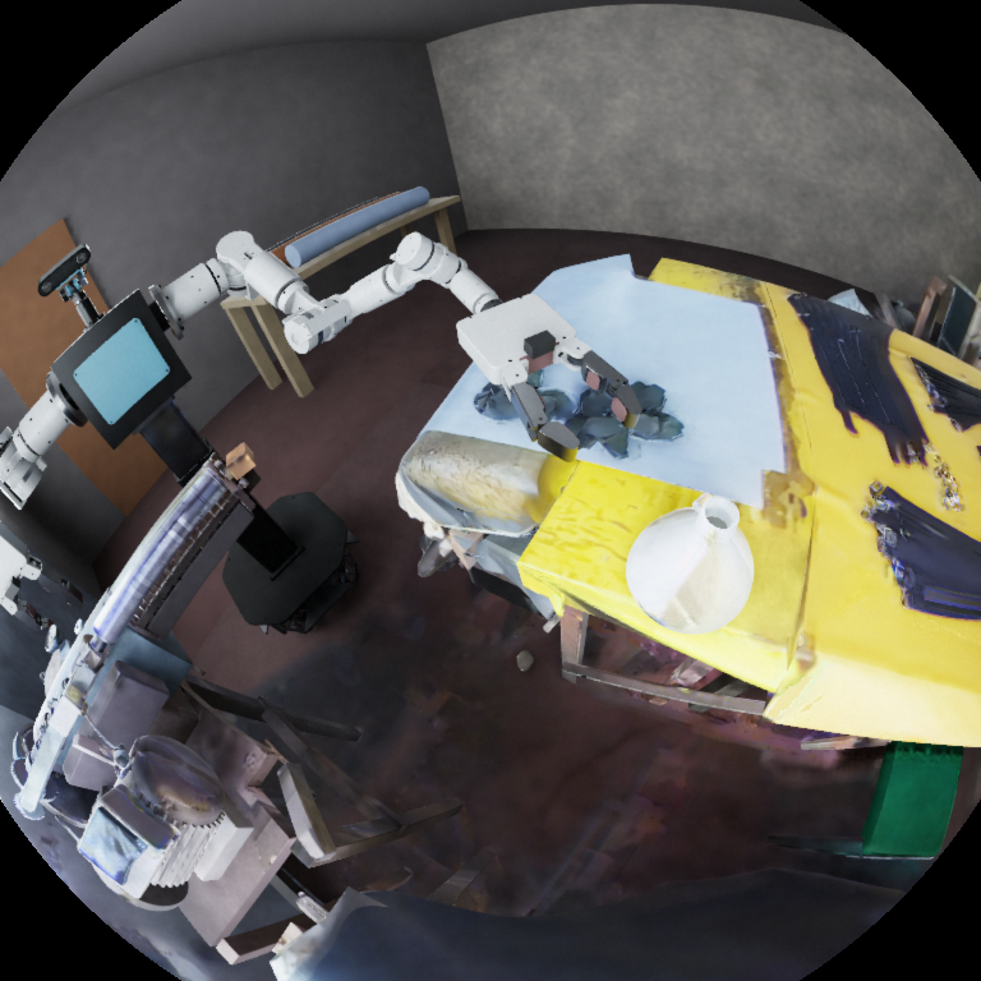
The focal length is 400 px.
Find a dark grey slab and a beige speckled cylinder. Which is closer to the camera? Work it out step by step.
Dark grey slab: pixel (604, 433), depth ≈ 52.2 cm
Beige speckled cylinder: pixel (516, 479), depth ≈ 62.8 cm
Depths: 52.2 < 62.8
Closer to the camera: dark grey slab
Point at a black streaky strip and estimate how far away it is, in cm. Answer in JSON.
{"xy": [864, 364], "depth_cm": 63.1}
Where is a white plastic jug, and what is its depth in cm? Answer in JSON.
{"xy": [682, 565], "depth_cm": 38.7}
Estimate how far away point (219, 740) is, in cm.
42.8
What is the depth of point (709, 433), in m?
0.590
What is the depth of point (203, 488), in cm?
35.9
